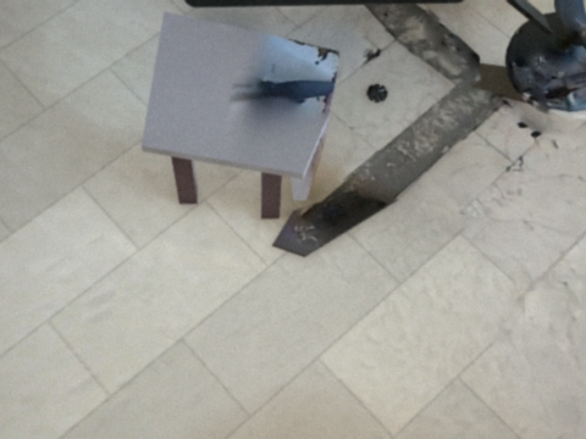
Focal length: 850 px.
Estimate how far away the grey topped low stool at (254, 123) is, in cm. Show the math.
Physical size ≈ 24.1 cm
Edge pixels: (149, 103), (325, 137)
Size in pixels = √((325 - 149)² + (137 - 103)²) = 179 px
Depth = focal length × physical size / size in pixels = 850 × 24.1 / 179 = 114.4 cm
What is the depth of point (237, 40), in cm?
118.6
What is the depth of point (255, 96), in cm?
114.2
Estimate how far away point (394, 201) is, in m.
1.314
